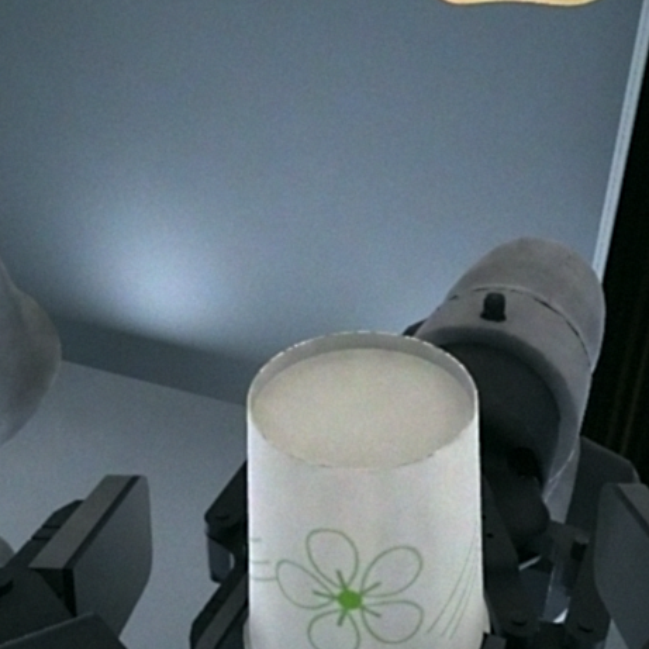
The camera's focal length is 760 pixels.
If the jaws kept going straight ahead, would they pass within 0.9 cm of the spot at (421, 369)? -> No.
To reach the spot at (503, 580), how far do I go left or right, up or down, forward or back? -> Right 4.0 cm / down 5.5 cm / forward 6.8 cm.
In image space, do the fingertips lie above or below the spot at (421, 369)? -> Below.
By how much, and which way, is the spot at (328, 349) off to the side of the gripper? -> Left 1.1 cm.
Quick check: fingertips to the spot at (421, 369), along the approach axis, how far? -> 4.5 cm.
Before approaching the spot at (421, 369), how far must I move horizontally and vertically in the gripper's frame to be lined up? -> Right 1.2 cm / up 1.7 cm.
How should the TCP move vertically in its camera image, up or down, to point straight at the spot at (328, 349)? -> Up.
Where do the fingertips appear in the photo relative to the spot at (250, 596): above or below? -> Above.
